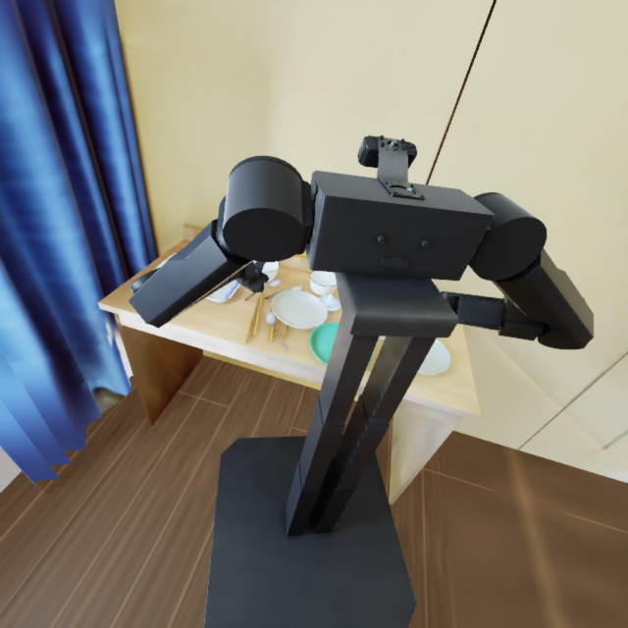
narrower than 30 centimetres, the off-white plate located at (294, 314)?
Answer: yes
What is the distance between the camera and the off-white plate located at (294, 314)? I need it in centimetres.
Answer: roughly 107.8 centimetres
